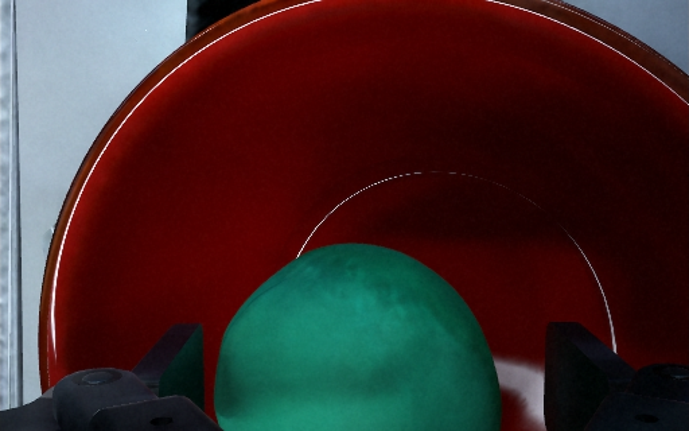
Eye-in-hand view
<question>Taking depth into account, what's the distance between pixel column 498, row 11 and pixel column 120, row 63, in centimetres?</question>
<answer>around 12.7 cm</answer>
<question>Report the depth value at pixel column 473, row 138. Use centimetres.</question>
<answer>around 18.1 cm</answer>
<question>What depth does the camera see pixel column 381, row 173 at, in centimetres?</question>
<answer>around 19.6 cm</answer>
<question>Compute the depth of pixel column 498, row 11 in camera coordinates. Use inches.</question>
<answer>around 5.3 in</answer>
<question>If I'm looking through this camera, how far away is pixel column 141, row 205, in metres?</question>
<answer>around 0.178 m</answer>
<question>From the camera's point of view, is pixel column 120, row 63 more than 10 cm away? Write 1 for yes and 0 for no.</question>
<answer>1</answer>
